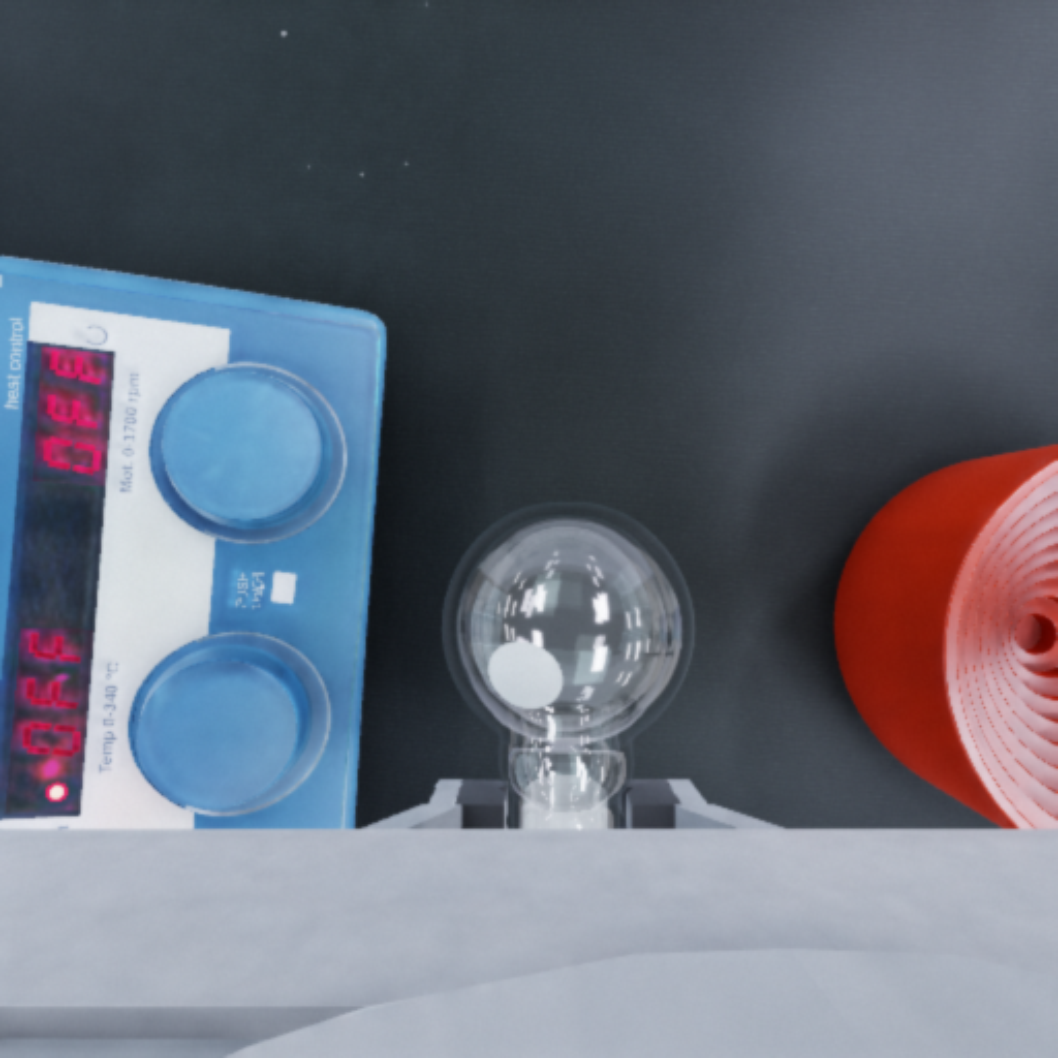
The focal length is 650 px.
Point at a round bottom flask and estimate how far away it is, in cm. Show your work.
Position in the image: (530, 614)
Edge pixels: (448, 665), (688, 665)
Size in the image = 688 - 448 = 240 px
Actual size: about 4.3 cm
Depth = focal length * actual size / size in the image = 650 * 4.3 / 240 = 11.6 cm
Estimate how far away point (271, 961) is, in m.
0.060
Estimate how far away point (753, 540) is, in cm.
18.4
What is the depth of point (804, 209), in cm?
18.6
